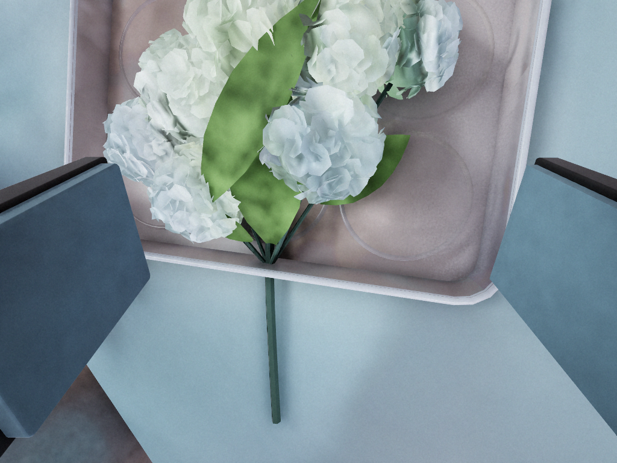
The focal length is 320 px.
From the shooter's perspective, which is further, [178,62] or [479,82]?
[479,82]

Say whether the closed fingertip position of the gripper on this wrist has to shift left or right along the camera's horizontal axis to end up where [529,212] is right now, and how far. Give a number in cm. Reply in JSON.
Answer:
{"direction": "right", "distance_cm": 4.1}

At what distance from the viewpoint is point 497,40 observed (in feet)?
0.665

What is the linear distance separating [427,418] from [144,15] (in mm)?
369

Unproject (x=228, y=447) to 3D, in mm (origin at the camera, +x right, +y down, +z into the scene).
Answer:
(-66, 175, 261)

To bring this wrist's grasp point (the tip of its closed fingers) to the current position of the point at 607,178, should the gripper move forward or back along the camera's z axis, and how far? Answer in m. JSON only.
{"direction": "back", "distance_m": 0.019}

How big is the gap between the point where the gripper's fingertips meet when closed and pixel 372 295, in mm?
171

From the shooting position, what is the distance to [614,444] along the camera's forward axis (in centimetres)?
20.5

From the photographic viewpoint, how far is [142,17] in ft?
0.824

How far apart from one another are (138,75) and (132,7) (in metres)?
0.123

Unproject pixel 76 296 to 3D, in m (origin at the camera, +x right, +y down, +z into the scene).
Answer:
(-0.039, 0.011, 0.053)

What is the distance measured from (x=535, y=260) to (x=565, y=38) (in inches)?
8.52

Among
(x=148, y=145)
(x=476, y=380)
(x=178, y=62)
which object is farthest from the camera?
(x=476, y=380)

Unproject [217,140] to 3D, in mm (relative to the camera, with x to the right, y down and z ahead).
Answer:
(-48, -48, 168)

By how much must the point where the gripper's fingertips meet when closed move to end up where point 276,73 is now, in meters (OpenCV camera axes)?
(-0.017, -0.072, 0.078)

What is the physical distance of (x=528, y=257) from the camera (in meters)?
0.063

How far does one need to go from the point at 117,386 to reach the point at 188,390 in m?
0.069

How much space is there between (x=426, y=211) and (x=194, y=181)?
0.150 metres

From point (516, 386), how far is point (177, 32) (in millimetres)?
313

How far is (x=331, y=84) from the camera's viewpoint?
145 millimetres

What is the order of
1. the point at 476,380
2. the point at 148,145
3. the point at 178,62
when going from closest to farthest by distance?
1. the point at 178,62
2. the point at 148,145
3. the point at 476,380

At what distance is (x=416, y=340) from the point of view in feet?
0.741

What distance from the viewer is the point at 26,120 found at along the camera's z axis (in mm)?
282

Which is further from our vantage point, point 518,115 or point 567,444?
point 567,444

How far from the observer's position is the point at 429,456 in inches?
9.01

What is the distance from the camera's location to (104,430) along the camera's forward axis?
0.282 meters

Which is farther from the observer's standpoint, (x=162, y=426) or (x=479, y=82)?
(x=162, y=426)
